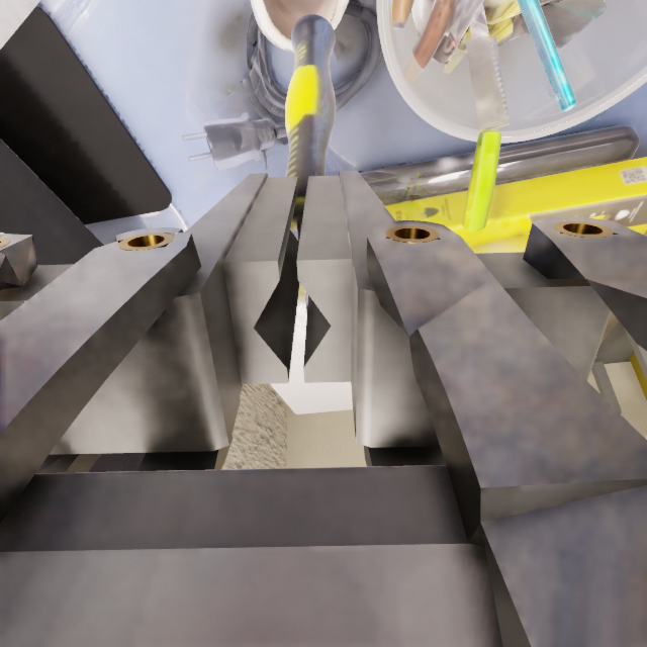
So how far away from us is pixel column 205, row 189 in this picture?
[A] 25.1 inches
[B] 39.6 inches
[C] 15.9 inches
[C]
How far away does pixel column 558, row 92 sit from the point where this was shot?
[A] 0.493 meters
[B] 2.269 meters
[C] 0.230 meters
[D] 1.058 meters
[C]
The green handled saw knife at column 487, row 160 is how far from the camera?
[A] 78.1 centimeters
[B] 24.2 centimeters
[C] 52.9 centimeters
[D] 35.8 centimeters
[B]
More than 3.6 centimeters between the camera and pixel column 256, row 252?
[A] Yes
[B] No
[A]
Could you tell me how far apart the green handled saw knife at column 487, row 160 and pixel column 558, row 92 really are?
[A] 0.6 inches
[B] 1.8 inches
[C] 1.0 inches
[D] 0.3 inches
[B]
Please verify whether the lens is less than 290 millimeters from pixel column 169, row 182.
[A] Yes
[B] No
[B]
